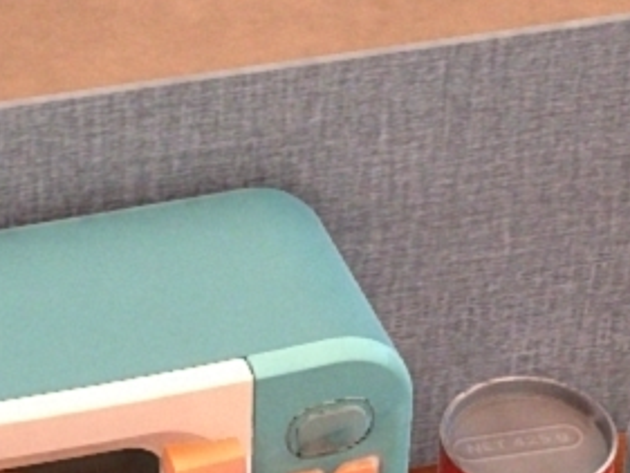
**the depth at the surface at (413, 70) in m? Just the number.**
2.10

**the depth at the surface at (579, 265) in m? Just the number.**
2.18

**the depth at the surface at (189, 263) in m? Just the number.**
2.07

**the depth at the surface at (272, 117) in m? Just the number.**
2.09

